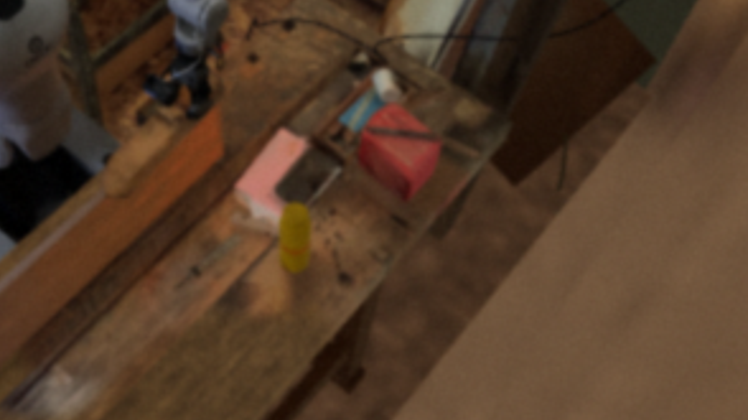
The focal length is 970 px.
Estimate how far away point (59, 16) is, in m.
2.025
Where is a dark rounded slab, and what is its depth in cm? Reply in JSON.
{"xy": [304, 179], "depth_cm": 230.4}
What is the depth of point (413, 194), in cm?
228.2
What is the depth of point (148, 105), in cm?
239.2
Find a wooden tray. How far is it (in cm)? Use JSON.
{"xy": [344, 141], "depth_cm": 237.9}
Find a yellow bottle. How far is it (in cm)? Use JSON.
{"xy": [291, 248], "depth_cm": 207.3}
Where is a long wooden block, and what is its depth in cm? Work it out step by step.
Location: (148, 146)
Edges: (104, 192), (216, 74)
Apparent span = √((216 - 104)² + (192 - 74)²) = 163 px
Real span ≈ 34.5 cm
Depth = focal length · real span / apparent span = 970 · 34.5 / 163 = 205.3 cm
